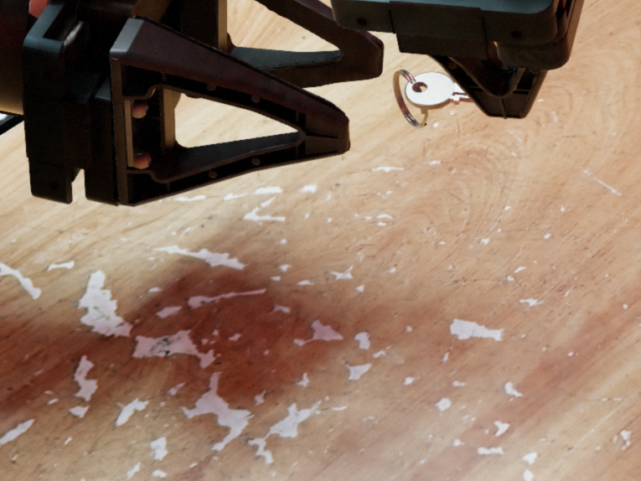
Judging from the image, how far is the key at 446,86 from pixel 405,148 (meters)? Answer: 0.131 m
Can you estimate how far pixel 86,441 is from pixel 532,222 (meters)? Answer: 0.187 m
what's the real distance pixel 348,357 to pixel 277,346
(in meters) Answer: 0.027 m
What distance separates the key at 446,86 from the camera (meters)? Answer: 0.679 m
Compute the depth of pixel 348,357 in camera coordinates. (in meters) Answer: 0.724 m
If you stretched a string from pixel 110,8 straight to pixel 507,223, how long would it be (meters)? Answer: 0.186 m
